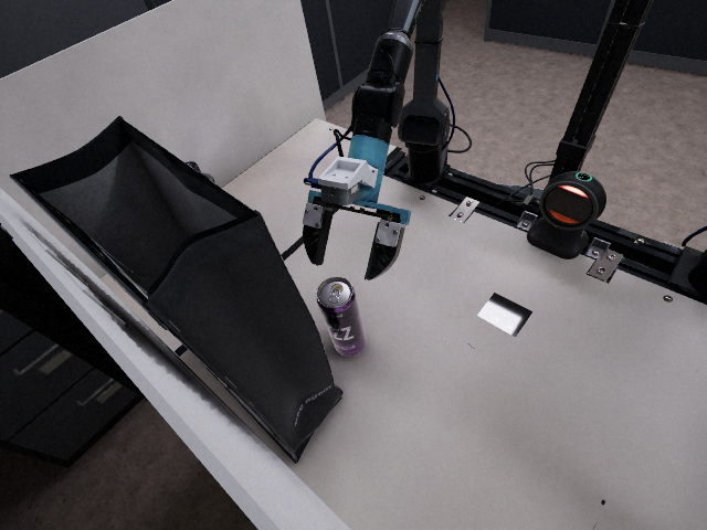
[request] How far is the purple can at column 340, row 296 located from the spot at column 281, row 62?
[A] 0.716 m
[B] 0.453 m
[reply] A
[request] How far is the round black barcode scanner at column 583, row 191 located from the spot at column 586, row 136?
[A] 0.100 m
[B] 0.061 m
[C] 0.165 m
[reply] A
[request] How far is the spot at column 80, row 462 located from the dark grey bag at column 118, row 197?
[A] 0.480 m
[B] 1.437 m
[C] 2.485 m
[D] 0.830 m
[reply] B
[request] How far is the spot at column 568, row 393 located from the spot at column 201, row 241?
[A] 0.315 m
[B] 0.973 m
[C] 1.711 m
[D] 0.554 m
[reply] D
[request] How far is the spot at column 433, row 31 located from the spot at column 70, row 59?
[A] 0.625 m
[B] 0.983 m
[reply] A
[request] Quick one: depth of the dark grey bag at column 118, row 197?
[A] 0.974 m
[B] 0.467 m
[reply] B
